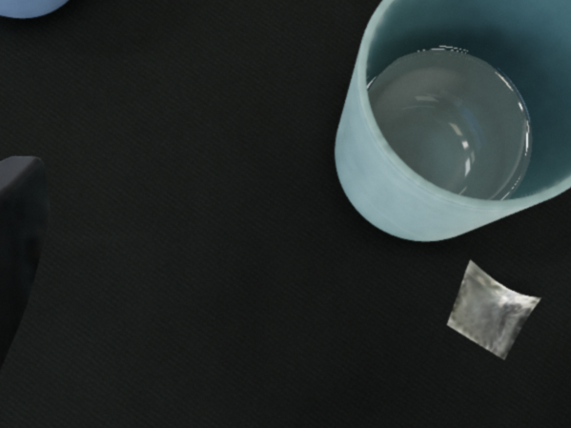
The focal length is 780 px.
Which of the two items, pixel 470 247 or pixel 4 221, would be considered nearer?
pixel 4 221

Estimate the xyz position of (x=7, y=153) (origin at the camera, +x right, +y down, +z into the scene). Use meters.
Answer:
(-0.110, -0.024, 0.307)

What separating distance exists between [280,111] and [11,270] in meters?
0.222

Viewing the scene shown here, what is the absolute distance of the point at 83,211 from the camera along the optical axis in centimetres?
30.4

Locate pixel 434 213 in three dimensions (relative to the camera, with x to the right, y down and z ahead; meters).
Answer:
(0.042, 0.000, 0.223)

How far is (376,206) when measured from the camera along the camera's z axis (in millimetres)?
258

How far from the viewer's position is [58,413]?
292 millimetres

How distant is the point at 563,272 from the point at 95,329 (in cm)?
18.2

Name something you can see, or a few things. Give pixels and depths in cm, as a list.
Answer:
- pale teal cup [435, 99]: 26.9 cm

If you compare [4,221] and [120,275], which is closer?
[4,221]

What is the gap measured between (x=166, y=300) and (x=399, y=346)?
0.091 metres

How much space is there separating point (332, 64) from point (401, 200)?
0.348 ft

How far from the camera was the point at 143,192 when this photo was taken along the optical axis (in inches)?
12.04

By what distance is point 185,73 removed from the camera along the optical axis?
12.35 inches

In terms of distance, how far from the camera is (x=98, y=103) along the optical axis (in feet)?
1.019

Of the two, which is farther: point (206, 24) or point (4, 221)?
point (206, 24)

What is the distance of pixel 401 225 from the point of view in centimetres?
26.2

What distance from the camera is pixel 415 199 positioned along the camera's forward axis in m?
0.217
